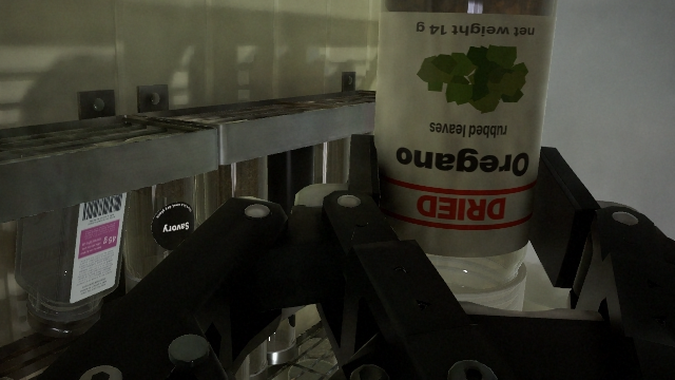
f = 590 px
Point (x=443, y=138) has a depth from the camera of 13.6cm.
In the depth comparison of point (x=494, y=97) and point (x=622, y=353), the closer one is point (x=622, y=353).
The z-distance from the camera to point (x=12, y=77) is 33.0cm.
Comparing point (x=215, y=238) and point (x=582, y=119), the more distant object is point (x=582, y=119).
